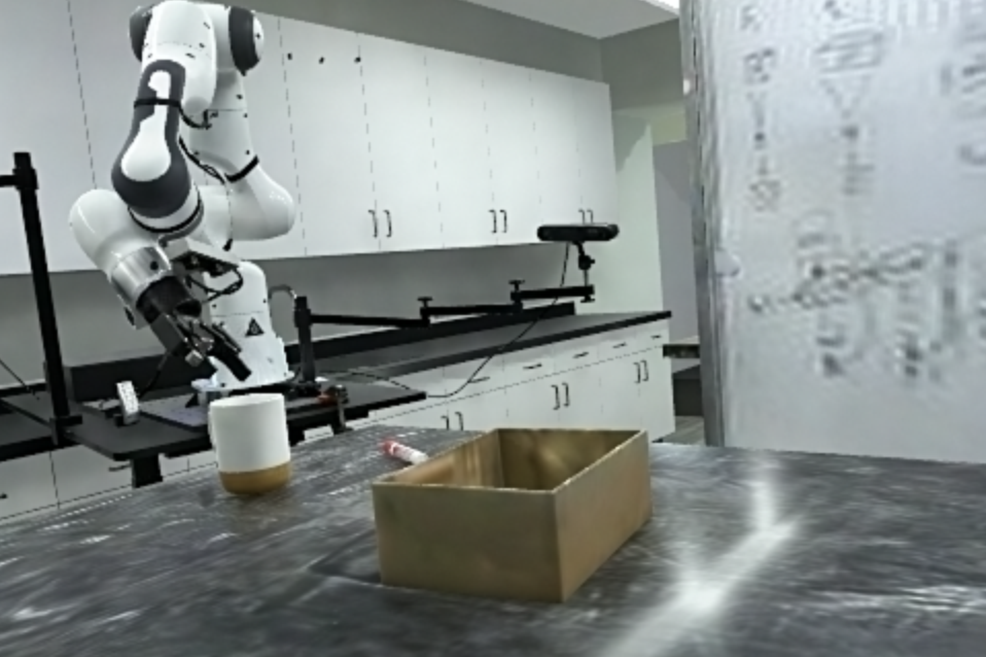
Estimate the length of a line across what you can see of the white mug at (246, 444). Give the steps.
True size: about 8.7 cm
Endpoints: (214, 448), (288, 439)
Apparent size = sqrt((288 - 214)^2 + (448 - 439)^2) = 75 px
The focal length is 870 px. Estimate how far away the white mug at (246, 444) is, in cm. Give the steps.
Depth = focal length * true size / apparent size = 870 * 8.7 / 75 = 100.9 cm
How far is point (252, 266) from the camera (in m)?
1.68
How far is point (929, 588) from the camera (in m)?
0.62
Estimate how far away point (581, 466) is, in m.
0.87
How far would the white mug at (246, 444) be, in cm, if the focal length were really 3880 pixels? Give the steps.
Depth = focal length * true size / apparent size = 3880 * 8.7 / 75 = 450.1 cm
